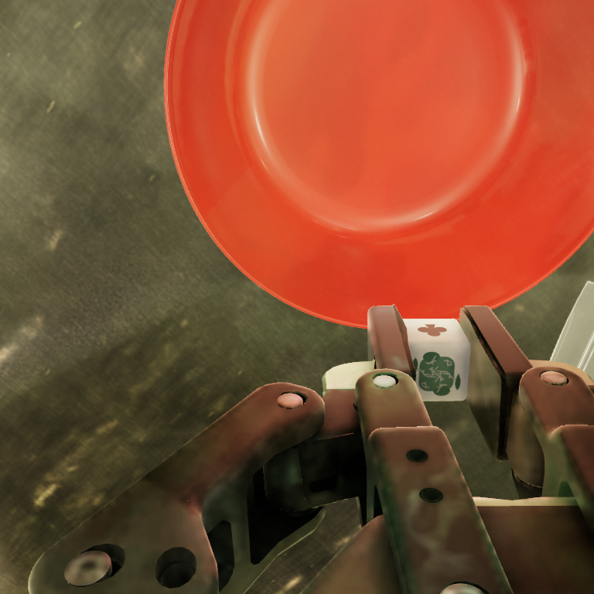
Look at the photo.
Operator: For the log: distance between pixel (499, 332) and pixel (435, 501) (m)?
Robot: 0.072
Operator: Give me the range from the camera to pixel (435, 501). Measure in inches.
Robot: 3.5
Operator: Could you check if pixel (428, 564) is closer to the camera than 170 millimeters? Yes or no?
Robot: Yes.
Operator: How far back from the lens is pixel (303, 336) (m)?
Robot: 0.241
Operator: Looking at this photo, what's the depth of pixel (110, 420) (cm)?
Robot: 25.6
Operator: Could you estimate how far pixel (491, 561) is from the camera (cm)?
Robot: 7.9
